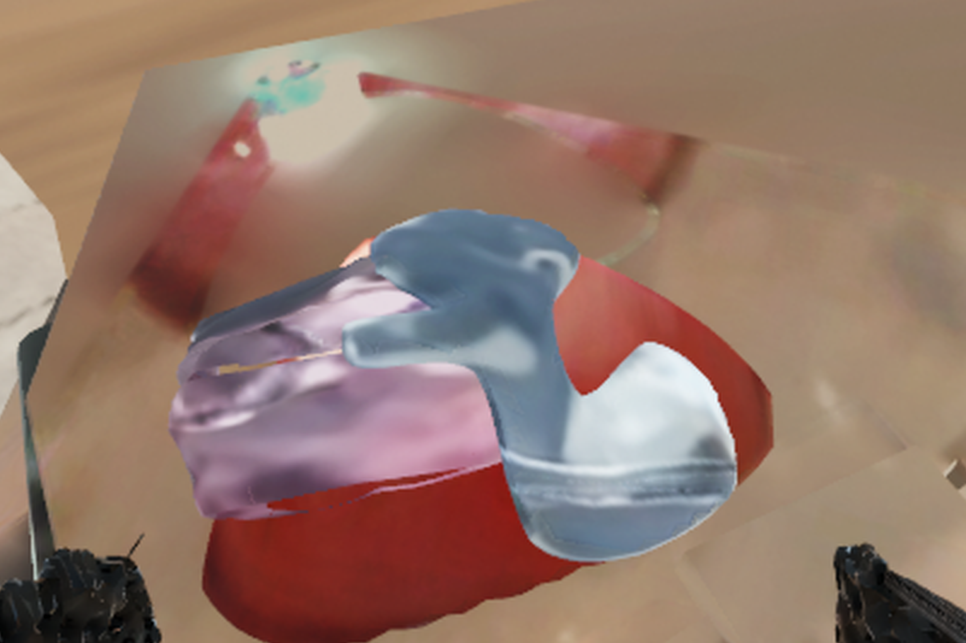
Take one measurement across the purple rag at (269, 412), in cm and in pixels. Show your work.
Real size ≈ 7.1 cm
Opposite edges: (175, 444), (418, 363)
Size in the image = √((418 - 175)² + (444 - 363)²) = 256 px
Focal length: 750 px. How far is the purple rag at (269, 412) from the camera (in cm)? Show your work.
Depth = focal length × real size / size in the image = 750 × 7.1 / 256 = 20.8 cm
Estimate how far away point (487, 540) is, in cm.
22.1
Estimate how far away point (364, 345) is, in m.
0.21
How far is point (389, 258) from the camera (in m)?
0.26
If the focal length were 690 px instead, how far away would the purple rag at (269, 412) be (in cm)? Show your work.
Depth = focal length × real size / size in the image = 690 × 7.1 / 256 = 19.1 cm
